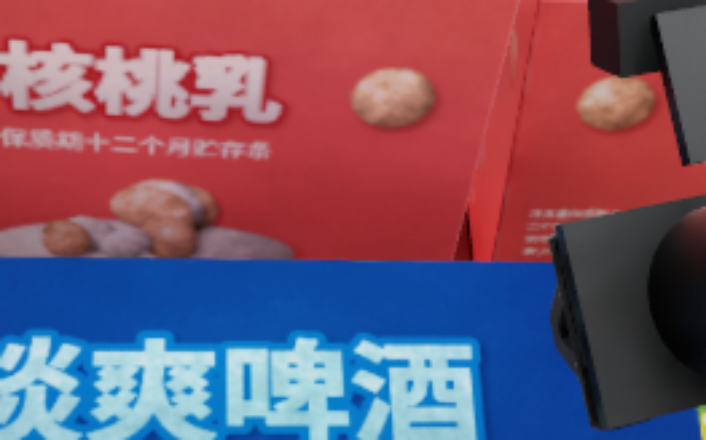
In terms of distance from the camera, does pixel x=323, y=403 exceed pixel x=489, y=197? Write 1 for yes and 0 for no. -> 0
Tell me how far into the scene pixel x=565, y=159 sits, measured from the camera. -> 92.6 centimeters
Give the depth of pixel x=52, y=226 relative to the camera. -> 90.8 centimeters
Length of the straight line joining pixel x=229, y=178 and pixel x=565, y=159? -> 18.9 centimeters
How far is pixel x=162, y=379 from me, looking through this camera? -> 69.0 centimeters
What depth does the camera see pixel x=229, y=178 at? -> 88.4 centimeters
